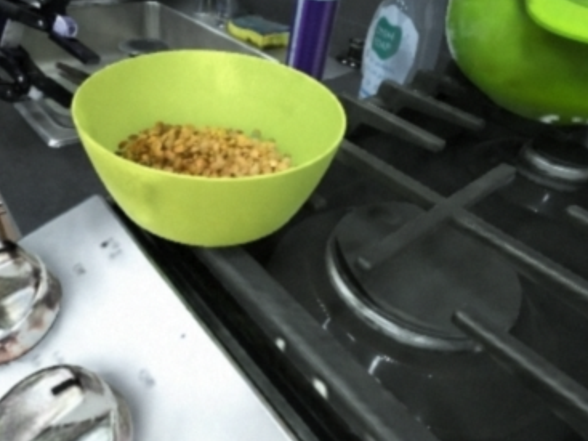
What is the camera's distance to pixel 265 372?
16.2cm

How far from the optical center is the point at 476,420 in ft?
0.694

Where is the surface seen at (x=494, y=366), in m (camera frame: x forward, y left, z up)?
(0.221, -0.097, -0.073)

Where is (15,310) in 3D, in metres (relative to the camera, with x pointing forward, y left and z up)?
(0.149, 0.116, -0.037)

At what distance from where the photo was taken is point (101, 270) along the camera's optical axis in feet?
0.601

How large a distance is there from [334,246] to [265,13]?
759mm

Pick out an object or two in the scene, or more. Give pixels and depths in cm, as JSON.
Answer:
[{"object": "small yellow green bowl", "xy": [207, 74], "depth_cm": 22.1}]

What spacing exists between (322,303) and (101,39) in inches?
33.50

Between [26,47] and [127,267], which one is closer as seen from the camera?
[127,267]

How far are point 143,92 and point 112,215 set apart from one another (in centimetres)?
6.9

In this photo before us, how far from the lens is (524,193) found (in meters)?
0.376

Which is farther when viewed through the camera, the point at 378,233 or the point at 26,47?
the point at 26,47

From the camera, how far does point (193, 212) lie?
0.143m

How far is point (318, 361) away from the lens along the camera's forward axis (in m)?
0.141

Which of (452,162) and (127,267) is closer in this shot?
(127,267)

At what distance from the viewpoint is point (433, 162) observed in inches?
15.97

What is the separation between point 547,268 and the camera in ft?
0.666

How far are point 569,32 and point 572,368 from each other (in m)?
0.179
